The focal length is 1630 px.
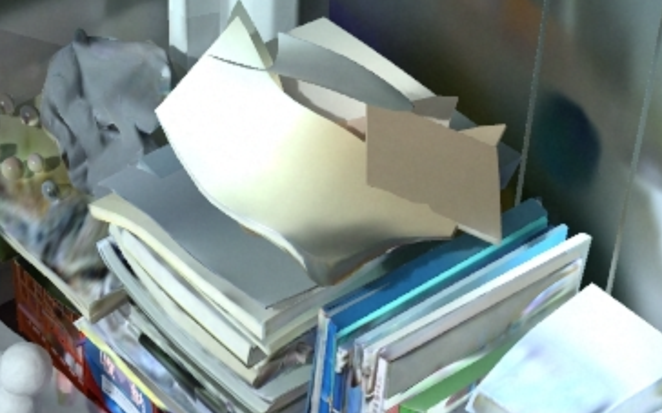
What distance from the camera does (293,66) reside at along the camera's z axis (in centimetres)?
106.5

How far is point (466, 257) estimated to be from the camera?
3.570 feet

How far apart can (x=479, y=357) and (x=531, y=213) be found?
0.11 meters

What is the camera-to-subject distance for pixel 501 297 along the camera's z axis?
3.471ft

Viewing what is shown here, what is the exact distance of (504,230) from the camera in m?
1.11

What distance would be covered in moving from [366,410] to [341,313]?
0.217 ft

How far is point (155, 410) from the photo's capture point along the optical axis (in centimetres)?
125.9

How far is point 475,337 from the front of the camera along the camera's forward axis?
1061 mm

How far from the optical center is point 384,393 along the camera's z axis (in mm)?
1031

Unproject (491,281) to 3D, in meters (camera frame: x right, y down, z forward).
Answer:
(0.106, 0.049, 1.069)

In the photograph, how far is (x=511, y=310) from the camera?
107.1 cm

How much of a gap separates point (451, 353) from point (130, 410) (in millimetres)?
356

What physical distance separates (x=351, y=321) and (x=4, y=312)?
1.712 ft

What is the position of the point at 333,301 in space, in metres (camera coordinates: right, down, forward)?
(0.002, 0.061, 1.045)
